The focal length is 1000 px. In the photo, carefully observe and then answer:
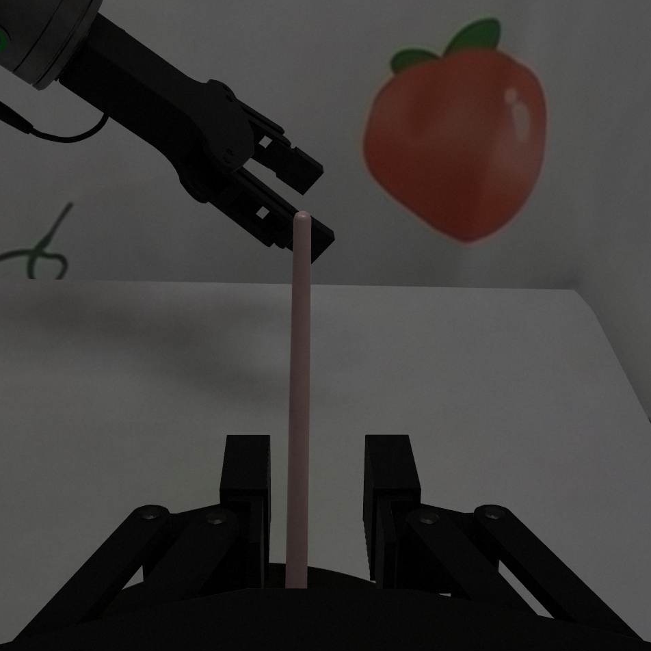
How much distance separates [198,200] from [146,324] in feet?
0.677

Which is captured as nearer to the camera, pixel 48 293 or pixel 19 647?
pixel 19 647

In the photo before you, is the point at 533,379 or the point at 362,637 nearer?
the point at 362,637

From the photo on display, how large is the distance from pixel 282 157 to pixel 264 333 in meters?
0.151

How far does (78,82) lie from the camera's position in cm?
45.7

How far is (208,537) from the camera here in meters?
0.150

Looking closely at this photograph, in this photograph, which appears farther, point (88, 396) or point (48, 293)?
point (48, 293)

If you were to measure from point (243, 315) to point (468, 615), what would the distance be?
55.4 cm

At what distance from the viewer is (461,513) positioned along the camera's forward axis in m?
0.164

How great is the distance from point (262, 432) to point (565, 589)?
0.453 meters

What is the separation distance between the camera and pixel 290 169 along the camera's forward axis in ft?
1.809

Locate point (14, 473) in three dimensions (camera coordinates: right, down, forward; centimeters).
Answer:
(-17.0, 8.1, 54.4)

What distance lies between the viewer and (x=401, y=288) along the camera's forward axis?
717 millimetres

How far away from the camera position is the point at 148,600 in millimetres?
135

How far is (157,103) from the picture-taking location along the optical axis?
46.6 centimetres

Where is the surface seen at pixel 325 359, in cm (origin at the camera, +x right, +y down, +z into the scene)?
(0.0, 2.2, 64.5)

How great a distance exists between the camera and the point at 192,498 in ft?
1.769
